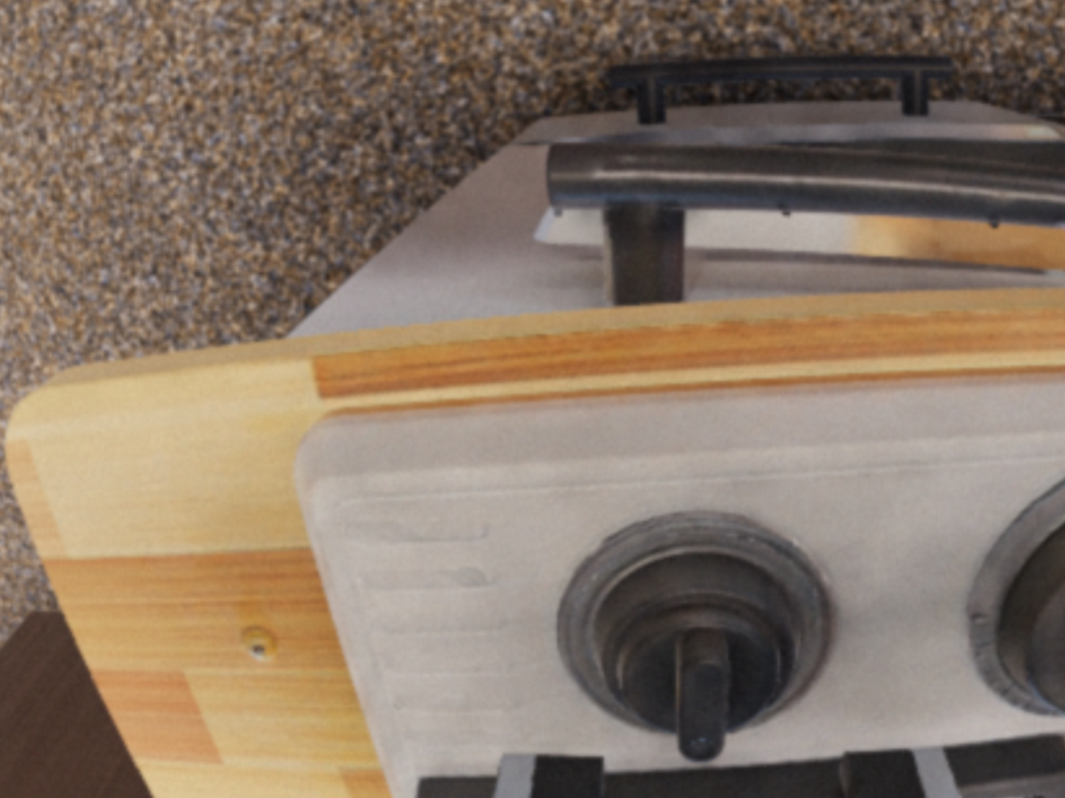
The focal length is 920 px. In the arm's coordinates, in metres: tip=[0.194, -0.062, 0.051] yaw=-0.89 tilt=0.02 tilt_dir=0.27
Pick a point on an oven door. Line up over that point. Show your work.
Oven door: at (687, 128)
Spot straight below the gripper: (718, 731)
Gap right in the image ≈ 0.009 m, after correcting for the viewing angle (in raw pixels, the point is left of the landing spot)
Gap up in the image ≈ 0.052 m
Image right, in the arm's axes = (cos(yaw), sin(yaw)) = (cos(-0.89), sin(-0.89)) = (0.629, -0.777)
Image up, in the arm's axes = (-sin(yaw), cos(yaw)) = (0.777, 0.629)
Move = gap right * image right + gap up * image up = 0.009 * (0.629, -0.777) + 0.052 * (0.777, 0.629) = (0.046, 0.026) m
New position = tip + move = (0.194, -0.062) + (0.046, 0.026) = (0.240, -0.036) m
Distance to move = sqrt(0.046^2 + 0.026^2) = 0.053 m
Lined up to begin with (within 0.02 m)? 0.053 >= 0.02, so no
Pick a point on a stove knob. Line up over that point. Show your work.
Stove knob: at (734, 625)
Spot straight below the gripper: (718, 731)
Gap right in the image ≈ 0.003 m
Gap up in the image ≈ 0.016 m
Image right, in the arm's axes = (cos(yaw), sin(yaw)) = (cos(-0.89), sin(-0.89)) = (0.629, -0.777)
Image up, in the arm's axes = (-sin(yaw), cos(yaw)) = (0.777, 0.629)
Move = gap right * image right + gap up * image up = 0.003 * (0.629, -0.777) + 0.016 * (0.777, 0.629) = (0.014, 0.008) m
New position = tip + move = (0.194, -0.062) + (0.014, 0.008) = (0.208, -0.054) m
Distance to move = sqrt(0.014^2 + 0.008^2) = 0.016 m
Lined up to begin with (within 0.02 m)? 0.016 < 0.02, so yes
